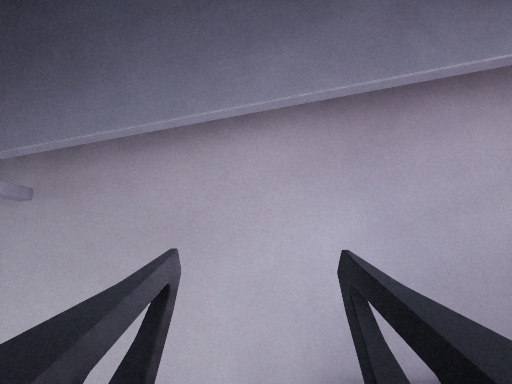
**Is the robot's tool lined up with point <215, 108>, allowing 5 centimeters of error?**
Nope

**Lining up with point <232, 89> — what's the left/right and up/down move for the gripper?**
Left: 4.8 centimeters, then up: 3.0 centimeters

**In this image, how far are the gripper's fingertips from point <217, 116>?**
Roughly 42.3 centimeters

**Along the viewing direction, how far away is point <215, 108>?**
Roughly 47.5 centimeters

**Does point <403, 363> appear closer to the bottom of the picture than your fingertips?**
Yep

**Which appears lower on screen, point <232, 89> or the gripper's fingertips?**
The gripper's fingertips

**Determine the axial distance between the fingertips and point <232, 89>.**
Roughly 42.8 centimeters

